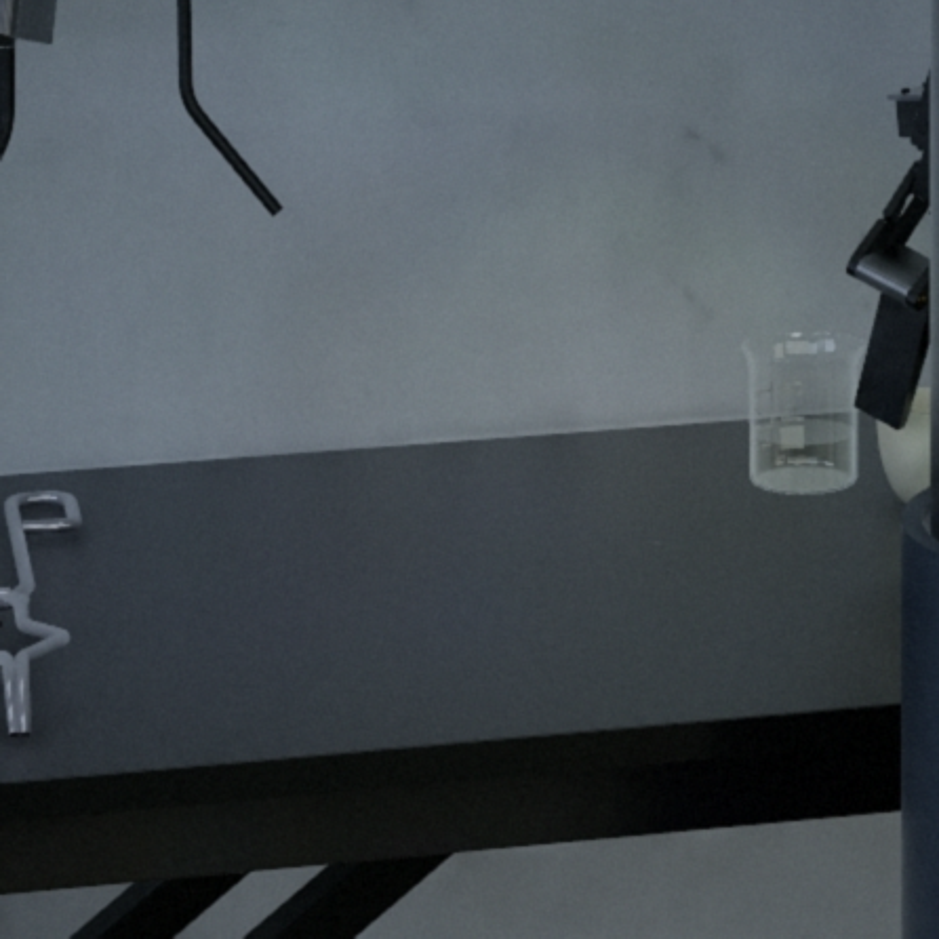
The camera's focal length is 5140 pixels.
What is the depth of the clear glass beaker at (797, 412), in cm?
216.2
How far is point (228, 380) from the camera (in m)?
2.250
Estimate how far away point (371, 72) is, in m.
2.231
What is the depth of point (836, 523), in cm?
213.4
